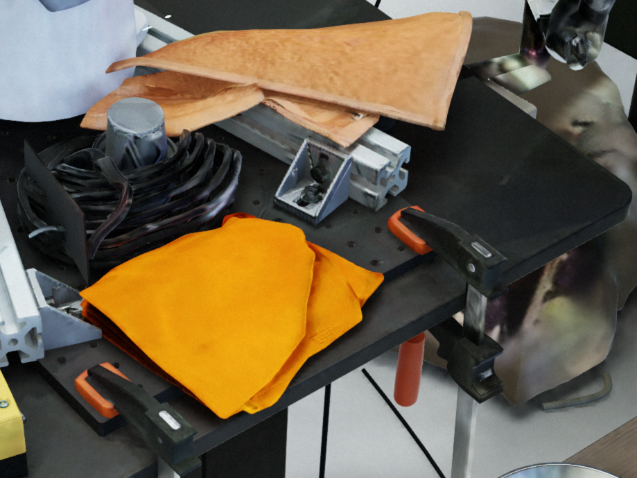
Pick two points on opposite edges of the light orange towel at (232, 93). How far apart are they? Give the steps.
Actual size: about 27.0 cm
Edges: (93, 105), (459, 74)
Apparent size = sqrt((459 - 93)^2 + (105 - 74)^2) = 367 px
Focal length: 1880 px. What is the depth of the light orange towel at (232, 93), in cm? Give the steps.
Depth = focal length * actual size / apparent size = 1880 * 27.0 / 367 = 138.3 cm
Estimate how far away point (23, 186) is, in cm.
131.2
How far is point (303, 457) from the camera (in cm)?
217.0
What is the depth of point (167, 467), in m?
1.170
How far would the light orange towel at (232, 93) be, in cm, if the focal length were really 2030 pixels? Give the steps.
Depth = focal length * actual size / apparent size = 2030 * 27.0 / 367 = 149.3 cm
